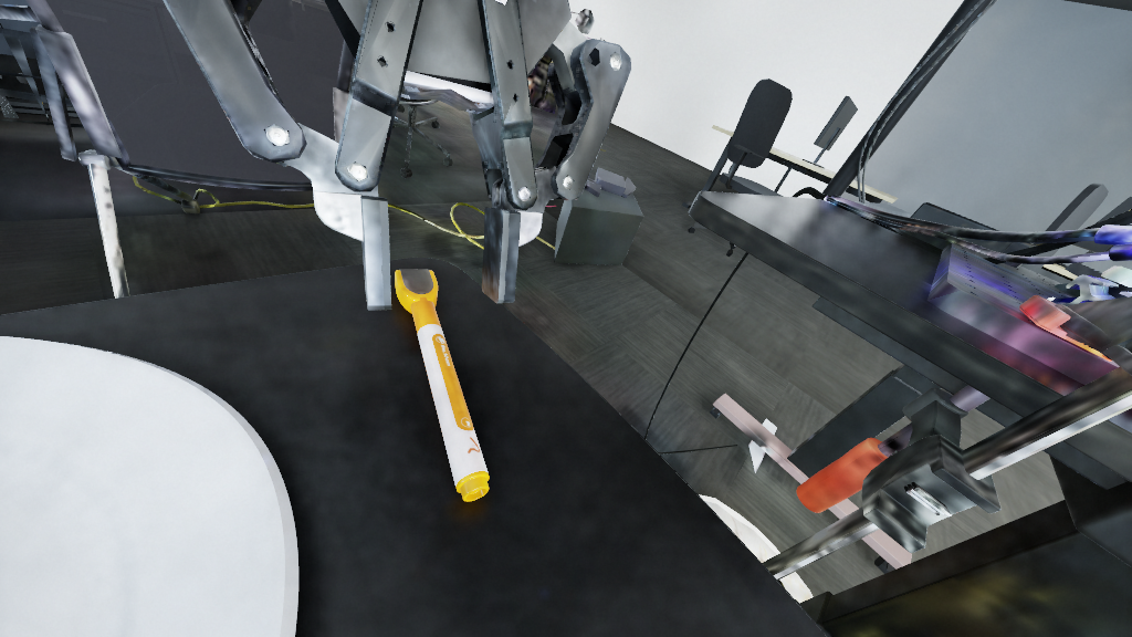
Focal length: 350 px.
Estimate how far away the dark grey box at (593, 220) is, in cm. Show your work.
True size ≈ 42.0 cm
Edge pixels: (561, 210), (635, 234)
Apparent size = sqrt((635 - 561)^2 + (234 - 210)^2) = 78 px
Distance = focal length * true size / apparent size = 350 * 42.0 / 78 = 188.5 cm
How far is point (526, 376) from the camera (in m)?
0.160
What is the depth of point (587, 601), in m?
0.100
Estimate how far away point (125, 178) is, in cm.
126.1
